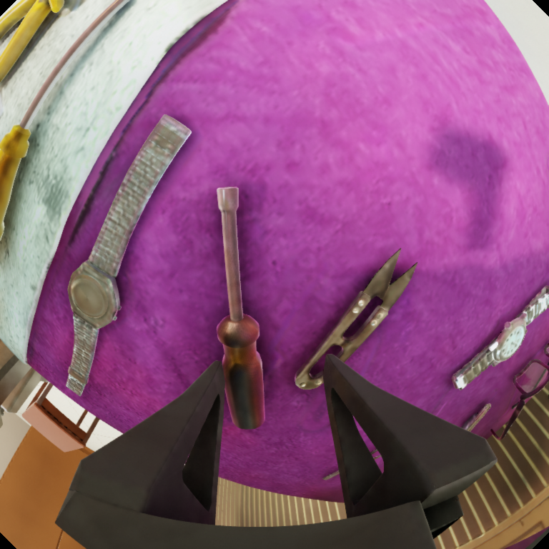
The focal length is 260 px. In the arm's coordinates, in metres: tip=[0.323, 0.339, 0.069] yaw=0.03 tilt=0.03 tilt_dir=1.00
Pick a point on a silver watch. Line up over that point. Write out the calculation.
Silver watch: pixel (104, 304)
Where the gripper would land: (270, 332)
Gap right in the image ≈ -0.085 m
Gap up in the image ≈ 0.024 m
Image right, in the arm's axes = (cos(yaw), sin(yaw)) = (cos(0.03), sin(0.03)) = (1.000, 0.030)
Image up, in the arm's axes = (-sin(yaw), cos(yaw)) = (-0.030, 1.000)
Move = gap right × image right + gap up × image up = -0.085 × (1.000, 0.030) + 0.024 × (-0.030, 1.000) = (-0.086, 0.021) m
Target = tip + move = (0.323, 0.339) + (-0.086, 0.021) = (0.237, 0.360) m
Distance to move = √((-0.086)² + 0.021²) = 0.089 m
Lined up already (within 0.02 m)? 0.089 ≥ 0.02, so no
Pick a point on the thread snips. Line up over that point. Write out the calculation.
Thread snips: pixel (354, 342)
Where the gripper would land: (270, 332)
Gap right in the image ≈ 0.045 m
Gap up in the image ≈ -0.004 m
Image right, in the arm's axes = (cos(yaw), sin(yaw)) = (cos(0.03), sin(0.03)) = (1.000, 0.030)
Image up, in the arm's axes = (-sin(yaw), cos(yaw)) = (-0.030, 1.000)
Move = gap right × image right + gap up × image up = 0.045 × (1.000, 0.030) + (-0.004) × (-0.030, 1.000) = (0.045, -0.003) m
Target = tip + move = (0.323, 0.339) + (0.045, -0.003) = (0.368, 0.336) m
Distance to move = √(0.045² + (-0.003)²) = 0.045 m
Lined up already (within 0.02 m)? 0.045 ≥ 0.02, so no
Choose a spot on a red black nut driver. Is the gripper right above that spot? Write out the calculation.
Red black nut driver: pixel (245, 353)
Where the gripper would land: (270, 332)
Gap right in the image ≈ -0.012 m
Gap up in the image ≈ 0.003 m
Image right, in the arm's axes = (cos(yaw), sin(yaw)) = (cos(0.03), sin(0.03)) = (1.000, 0.030)
Image up, in the arm's axes = (-sin(yaw), cos(yaw)) = (-0.030, 1.000)
Move = gap right × image right + gap up × image up = -0.012 × (1.000, 0.030) + 0.003 × (-0.030, 1.000) = (-0.012, 0.003) m
Target = tip + move = (0.323, 0.339) + (-0.012, 0.003) = (0.311, 0.342) m
Distance to move = √((-0.012)² + 0.003²) = 0.012 m
Lined up (within 0.02 m)? 0.012 < 0.02, so yes
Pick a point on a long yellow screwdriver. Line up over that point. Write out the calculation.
Long yellow screwdriver: pixel (13, 143)
Where the gripper would land: (270, 332)
Gap right in the image ≈ -0.125 m
Gap up in the image ≈ 0.114 m
Image right, in the arm's axes = (cos(yaw), sin(yaw)) = (cos(0.03), sin(0.03)) = (1.000, 0.030)
Image up, in the arm's axes = (-sin(yaw), cos(yaw)) = (-0.030, 1.000)
Move = gap right × image right + gap up × image up = -0.125 × (1.000, 0.030) + 0.114 × (-0.030, 1.000) = (-0.128, 0.110) m
Target = tip + move = (0.323, 0.339) + (-0.128, 0.110) = (0.195, 0.449) m
Distance to move = √((-0.128)² + 0.110²) = 0.169 m
Lined up already (within 0.02 m)? 0.169 ≥ 0.02, so no
